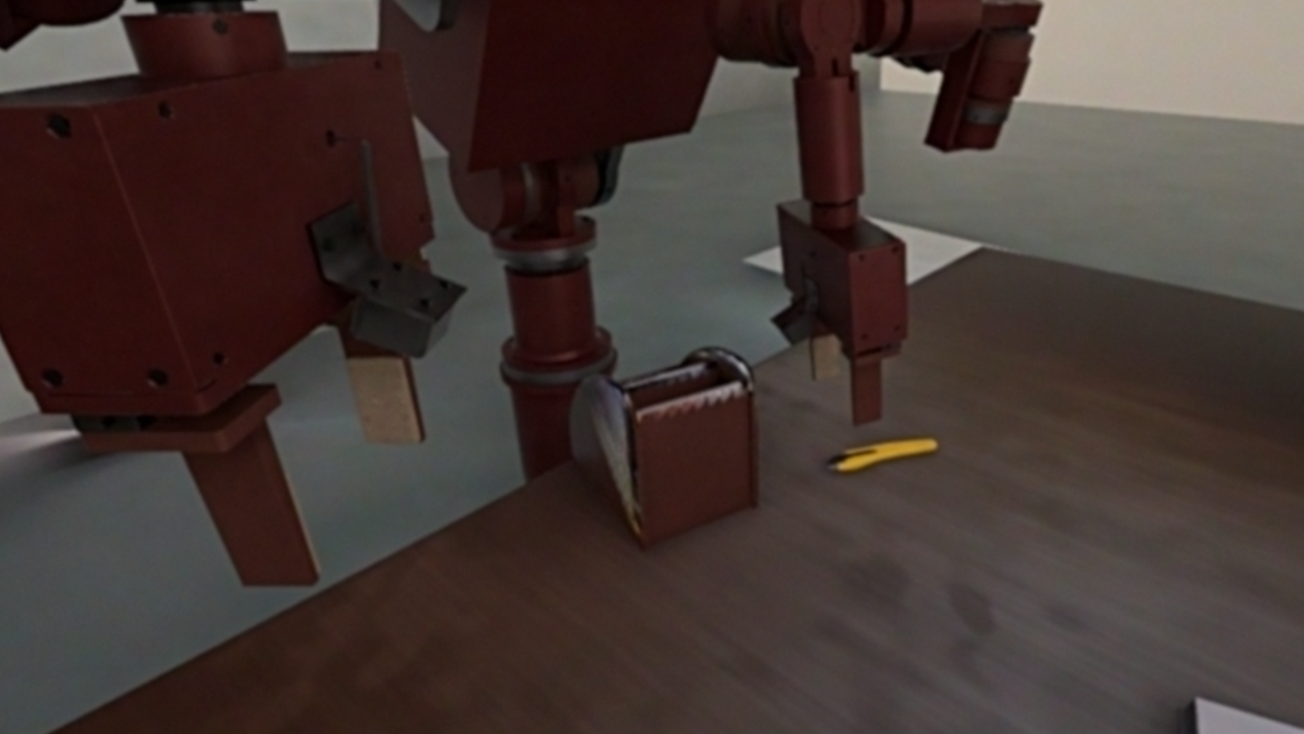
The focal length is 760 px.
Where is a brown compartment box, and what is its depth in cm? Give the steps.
Location: (685, 477)
Opposite edges: (652, 372), (693, 529)
Size in pixels = √((693 - 652)² + (529 - 372)²) = 162 px
Real size ≈ 12.4 cm
Depth = focal length × real size / size in pixels = 760 × 12.4 / 162 = 58.2 cm
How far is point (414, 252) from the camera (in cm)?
29.2
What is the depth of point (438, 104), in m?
0.67
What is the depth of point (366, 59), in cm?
25.8
